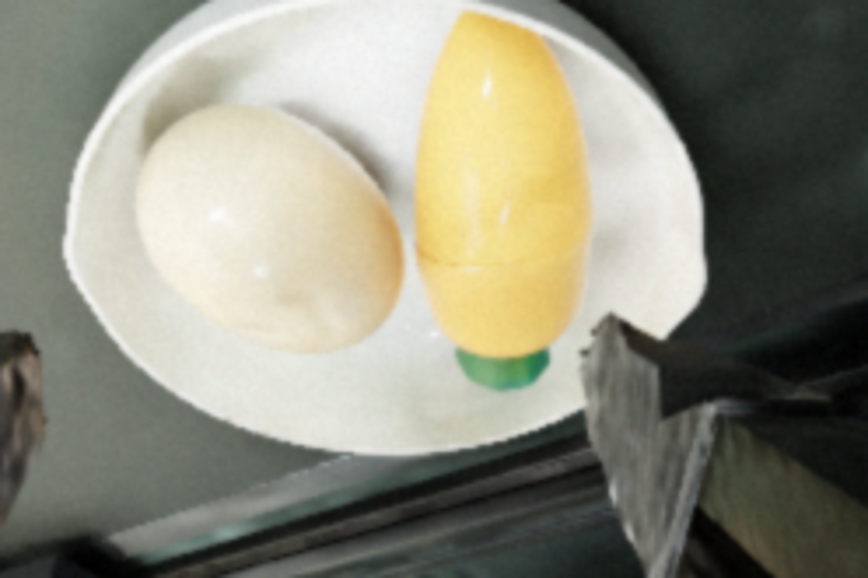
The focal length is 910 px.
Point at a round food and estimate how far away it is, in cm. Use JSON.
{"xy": [327, 239], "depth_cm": 16.1}
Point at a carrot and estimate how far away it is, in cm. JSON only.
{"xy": [533, 229], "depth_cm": 16.2}
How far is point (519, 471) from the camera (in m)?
0.265
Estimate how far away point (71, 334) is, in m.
0.238
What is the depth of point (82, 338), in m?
0.238
